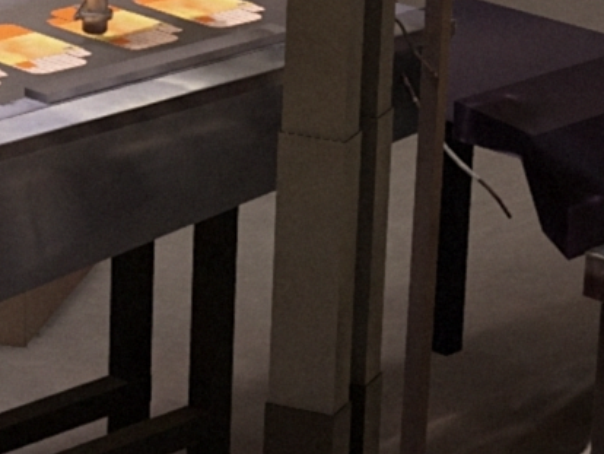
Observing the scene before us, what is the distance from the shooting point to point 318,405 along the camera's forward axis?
368.6cm

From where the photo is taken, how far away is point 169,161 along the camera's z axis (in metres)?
4.295

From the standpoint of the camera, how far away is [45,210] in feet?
13.642

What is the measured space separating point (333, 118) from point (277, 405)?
0.331 metres

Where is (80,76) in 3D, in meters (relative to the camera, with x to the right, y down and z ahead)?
(-0.272, -0.185, 4.262)

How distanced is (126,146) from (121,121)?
0.046 m

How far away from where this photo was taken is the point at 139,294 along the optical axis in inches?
193.98

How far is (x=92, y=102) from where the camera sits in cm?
420.3

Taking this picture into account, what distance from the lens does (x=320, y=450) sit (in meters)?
3.699

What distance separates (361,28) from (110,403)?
1.473m

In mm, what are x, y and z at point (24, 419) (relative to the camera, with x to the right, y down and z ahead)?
(-387, 268, 4814)

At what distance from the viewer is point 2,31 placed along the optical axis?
4.469 metres

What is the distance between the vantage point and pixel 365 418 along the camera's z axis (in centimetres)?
377.7

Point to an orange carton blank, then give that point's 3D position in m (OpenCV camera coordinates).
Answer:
(219, 6), at (-0.110, -0.294, 4.622)
